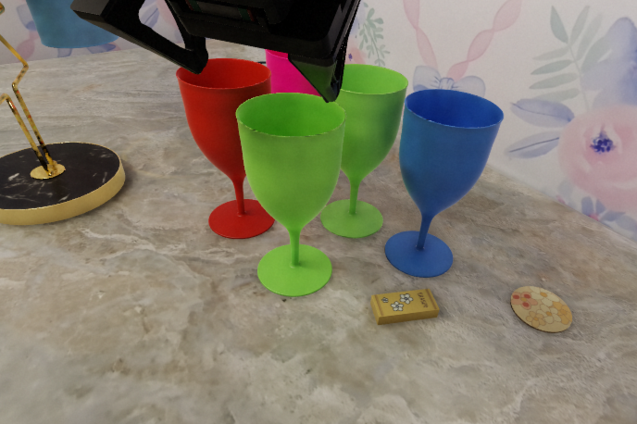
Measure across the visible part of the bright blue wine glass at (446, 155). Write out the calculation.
True size: about 18.3 cm
Edges: (430, 277), (456, 90)
Size in pixels = sqrt((456 - 430)^2 + (277 - 90)^2) = 189 px
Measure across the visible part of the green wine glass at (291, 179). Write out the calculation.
True size: about 18.4 cm
Edges: (291, 92), (291, 297)
Size in pixels = 297 - 92 = 205 px
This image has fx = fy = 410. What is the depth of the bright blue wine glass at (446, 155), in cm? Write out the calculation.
Depth = focal length * true size / size in pixels = 410 * 18.3 / 189 = 39.7 cm
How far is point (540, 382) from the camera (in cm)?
33.2
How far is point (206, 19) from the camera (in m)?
0.173
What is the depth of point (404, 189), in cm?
54.6
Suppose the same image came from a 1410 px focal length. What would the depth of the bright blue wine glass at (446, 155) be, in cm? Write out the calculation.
Depth = focal length * true size / size in pixels = 1410 * 18.3 / 189 = 136.5 cm
